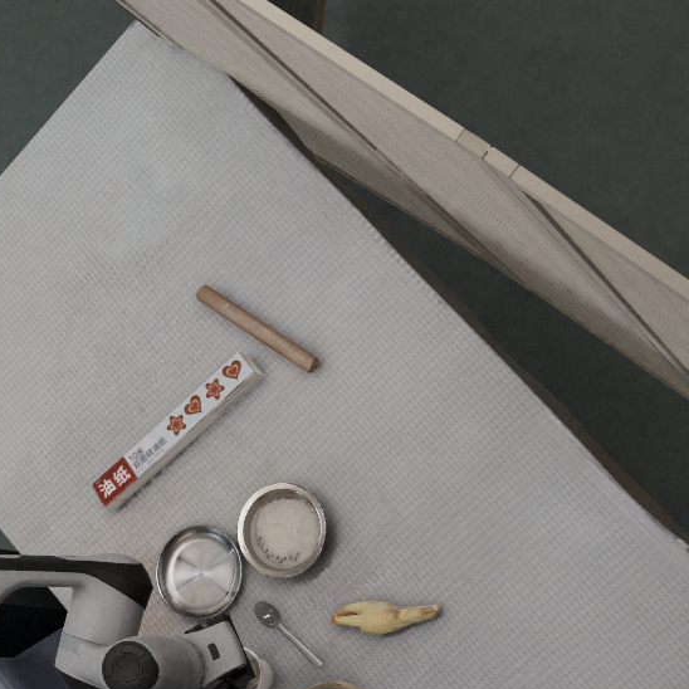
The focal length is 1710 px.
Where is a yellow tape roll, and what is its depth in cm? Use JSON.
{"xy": [325, 687], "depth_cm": 239.4}
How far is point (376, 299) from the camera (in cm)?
251.9
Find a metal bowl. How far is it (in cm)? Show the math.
Pixel: (254, 504)
Edges: (281, 482), (281, 578)
Size in pixels = 578 - 482 = 96 px
Actual size ~ 13.7 cm
Depth = focal length * actual size / size in pixels = 1710 * 13.7 / 96 = 244.0 cm
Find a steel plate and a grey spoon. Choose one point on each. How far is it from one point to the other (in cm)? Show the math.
Steel plate: at (192, 575), depth ~ 256.0 cm
Grey spoon: at (269, 620), depth ~ 249.7 cm
Difference in the image plane ~ 12.6 cm
Depth difference = 256.0 - 249.7 = 6.3 cm
Distance = sqrt(difference in the image plane**2 + depth difference**2) = sqrt(12.6**2 + 6.3**2) = 14.1 cm
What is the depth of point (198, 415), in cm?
255.7
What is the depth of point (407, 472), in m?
2.45
